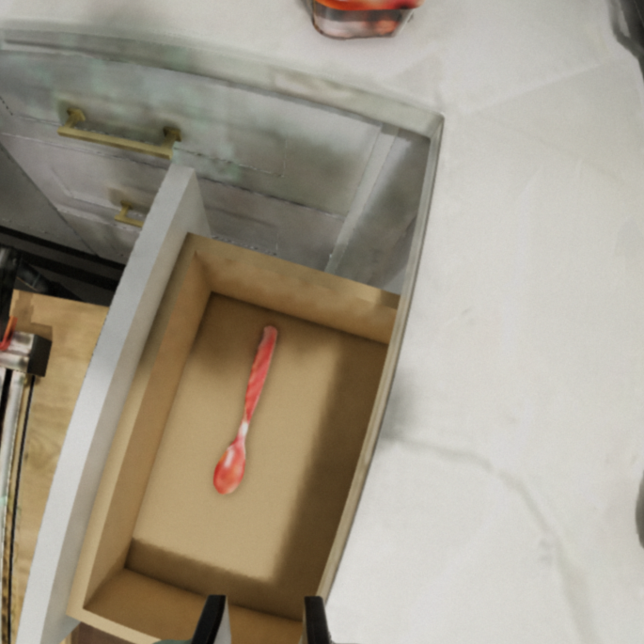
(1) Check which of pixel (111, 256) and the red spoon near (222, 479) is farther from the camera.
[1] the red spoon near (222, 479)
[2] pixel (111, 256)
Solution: 2
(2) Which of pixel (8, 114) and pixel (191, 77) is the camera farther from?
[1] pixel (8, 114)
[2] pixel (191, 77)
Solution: 1
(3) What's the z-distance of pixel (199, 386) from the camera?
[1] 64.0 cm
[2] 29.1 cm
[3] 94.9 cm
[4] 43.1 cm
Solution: 4
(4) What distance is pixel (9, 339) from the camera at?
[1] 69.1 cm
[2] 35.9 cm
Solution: 2
